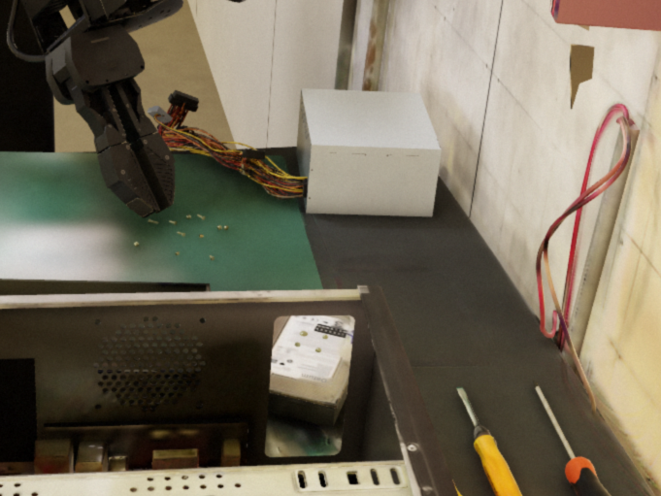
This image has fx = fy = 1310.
Need to know if pixel (248, 196) is further from the camera than pixel (339, 313). Answer yes or no. yes
Need to know if the yellow screwdriver at (495, 467) is further from the camera than pixel (243, 490). Answer yes or no. yes
Need to know if pixel (310, 483) is further from the camera than pixel (78, 154). Answer yes or no. no
Range to pixel (64, 96)? roughly 129.1 cm
Along the viewing direction, how far away is pixel (186, 177)? roughly 141.7 cm
What's the 3D distance the yellow screwdriver at (495, 467) to pixel (243, 490)? roughly 32.2 cm
dist pixel (64, 96) to pixel (186, 177)? roughly 18.1 cm
